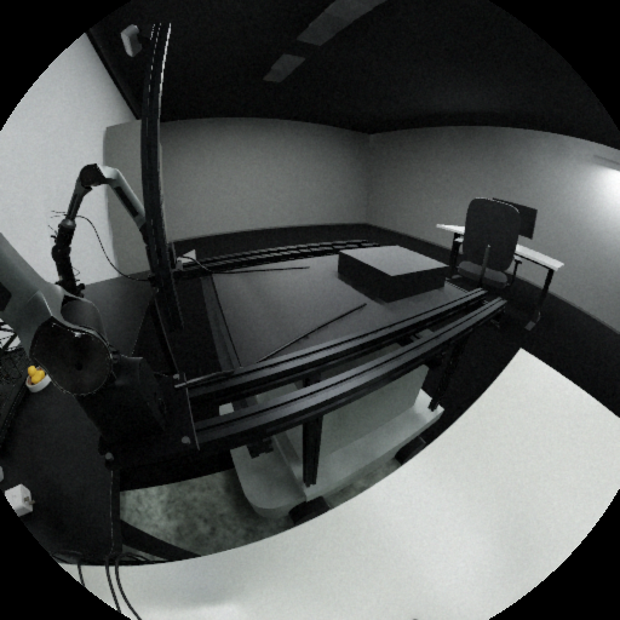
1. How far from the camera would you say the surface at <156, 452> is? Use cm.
18.6 centimetres
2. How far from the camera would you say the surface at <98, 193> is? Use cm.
146.0 centimetres
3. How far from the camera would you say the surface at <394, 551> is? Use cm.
12.7 centimetres
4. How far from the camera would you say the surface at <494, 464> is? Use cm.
18.5 centimetres
